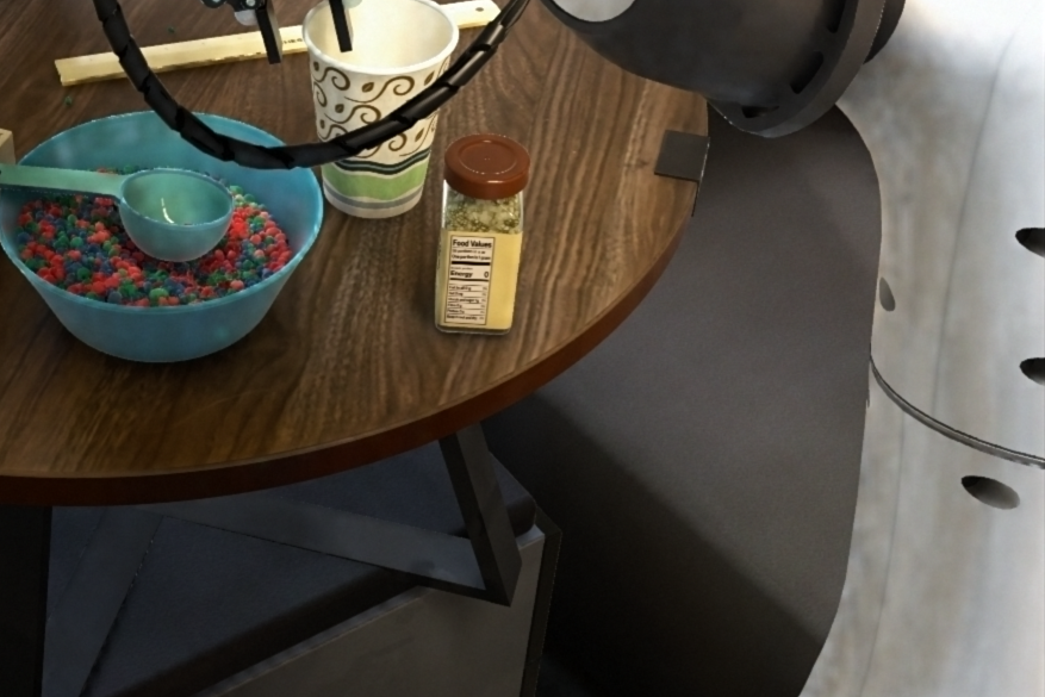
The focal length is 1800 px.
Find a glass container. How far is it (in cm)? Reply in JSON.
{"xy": [495, 237], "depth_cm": 93.6}
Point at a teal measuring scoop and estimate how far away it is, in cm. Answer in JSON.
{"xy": [186, 229], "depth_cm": 93.9}
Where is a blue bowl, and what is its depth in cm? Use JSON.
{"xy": [244, 307], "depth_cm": 92.1}
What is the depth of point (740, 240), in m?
2.03
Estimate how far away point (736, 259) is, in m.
2.00
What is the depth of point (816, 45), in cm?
41.7
